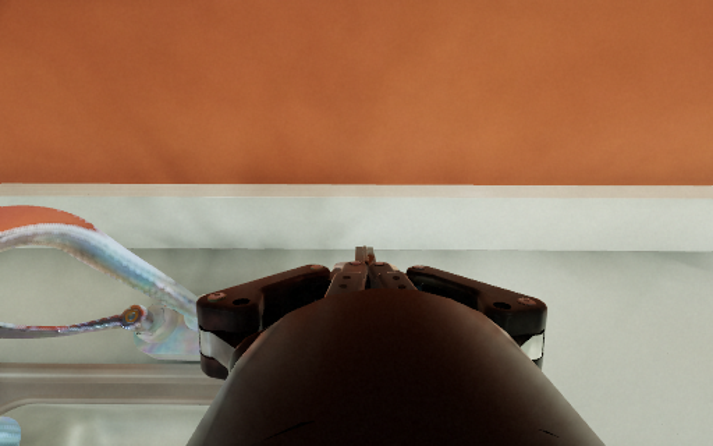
Input: Give me the side offset to the faucet handle, measured from the fingertips.
Output: 18.6 cm to the left or so.
Input: Across and up/down, how far is the point at (100, 314) from where the TCP is pointing?
Output: 27.1 cm to the left and 9.4 cm down to line up with the point at (100, 314).
Input: Within 5 cm, is the end effector aimed at the point at (334, 227)? Reply YES or NO.
Output: YES
Input: What lateral offset do the fingertips have to make up to be aligned with the point at (208, 92)?
Output: Best guess: 10.1 cm to the left.
Input: In the direction the gripper is pointing, how far off is the faucet handle?
Output: Around 4.9 cm forward.
Input: Would moving the gripper 1.4 cm in its pointing direction leave it still before the point at (208, 92)? Reply YES or NO.
Output: YES
Input: From the wrist camera's point of view, how high or low is the faucet handle relative to the gripper's aim?
Output: That's 6.5 cm down, gripper frame.
Input: vertical distance from gripper axis to the point at (208, 92) (end-effector frame)?
Output: Roughly 10.6 cm up.
